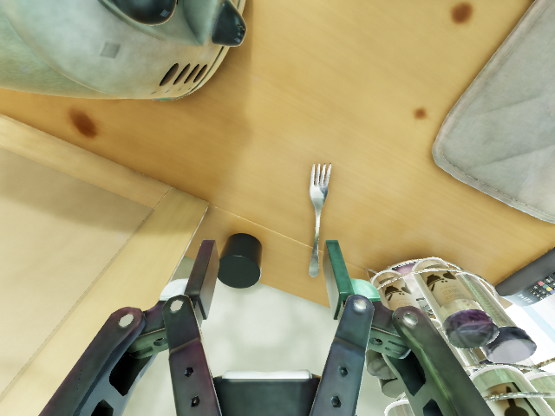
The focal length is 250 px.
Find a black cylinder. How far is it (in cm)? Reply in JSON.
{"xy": [235, 262], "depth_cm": 29.3}
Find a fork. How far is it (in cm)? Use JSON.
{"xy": [321, 190], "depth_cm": 28.6}
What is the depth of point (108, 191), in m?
0.247
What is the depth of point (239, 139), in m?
0.262
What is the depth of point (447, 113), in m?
0.240
